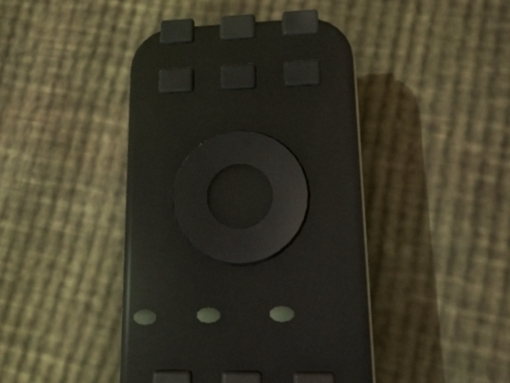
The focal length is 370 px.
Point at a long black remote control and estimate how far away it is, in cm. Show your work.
Pixel: (278, 140)
Opposite edges: (123, 268), (368, 268)
Apparent size = 368 - 123 = 245 px
Physical size ≈ 5.1 cm
Depth = focal length * physical size / apparent size = 370 * 5.1 / 245 = 7.7 cm
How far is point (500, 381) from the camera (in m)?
0.101
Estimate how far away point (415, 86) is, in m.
0.114
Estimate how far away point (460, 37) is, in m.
0.115
